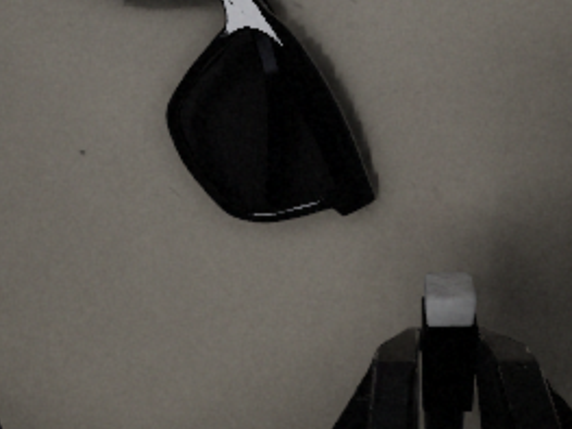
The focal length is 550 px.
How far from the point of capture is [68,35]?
20.4 cm

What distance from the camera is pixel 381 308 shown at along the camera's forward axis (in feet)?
0.675

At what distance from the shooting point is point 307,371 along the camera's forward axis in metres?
0.219

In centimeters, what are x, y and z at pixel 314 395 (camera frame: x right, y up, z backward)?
(1.5, -7.6, -22.1)

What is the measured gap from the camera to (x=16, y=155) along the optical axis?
0.219m

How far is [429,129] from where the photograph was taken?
0.186 meters

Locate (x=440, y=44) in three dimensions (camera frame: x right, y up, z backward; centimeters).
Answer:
(5.4, 5.4, -17.9)

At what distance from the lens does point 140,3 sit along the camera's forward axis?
0.197 metres

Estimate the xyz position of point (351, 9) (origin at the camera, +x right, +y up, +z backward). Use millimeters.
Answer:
(25, 63, -183)

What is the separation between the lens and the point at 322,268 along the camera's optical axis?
207 millimetres

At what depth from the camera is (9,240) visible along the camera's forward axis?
22.9cm

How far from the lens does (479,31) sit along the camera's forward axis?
0.574 feet
